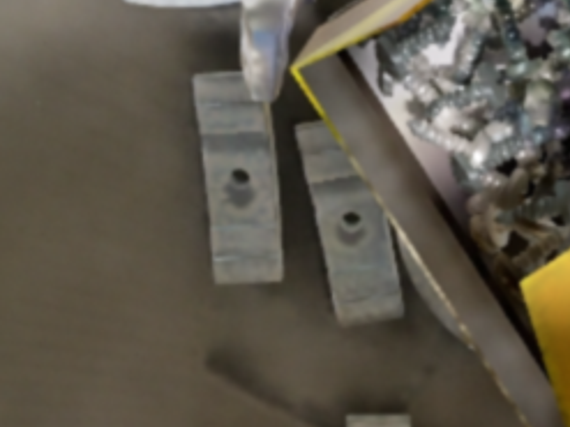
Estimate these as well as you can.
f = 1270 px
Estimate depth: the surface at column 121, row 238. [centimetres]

18.9 centimetres

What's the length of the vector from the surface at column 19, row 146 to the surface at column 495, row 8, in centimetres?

7.1 centimetres

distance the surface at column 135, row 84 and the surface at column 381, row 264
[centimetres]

4.3 centimetres

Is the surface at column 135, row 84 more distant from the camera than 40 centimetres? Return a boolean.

false

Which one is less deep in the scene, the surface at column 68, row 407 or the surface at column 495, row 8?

the surface at column 495, row 8

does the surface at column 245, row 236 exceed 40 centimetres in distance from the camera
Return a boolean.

false

